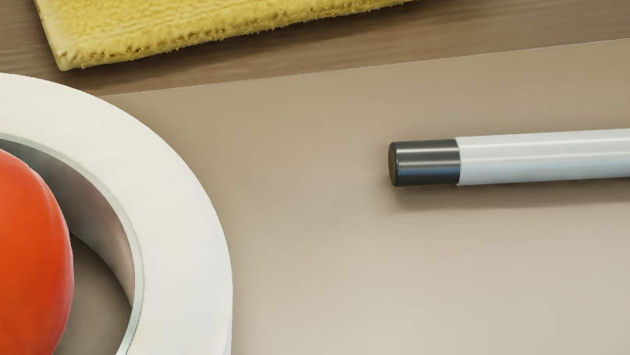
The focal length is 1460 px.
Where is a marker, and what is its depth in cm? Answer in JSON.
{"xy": [536, 150], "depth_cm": 31.7}
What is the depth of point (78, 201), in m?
0.306
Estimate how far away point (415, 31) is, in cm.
54.0
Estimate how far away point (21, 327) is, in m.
0.264
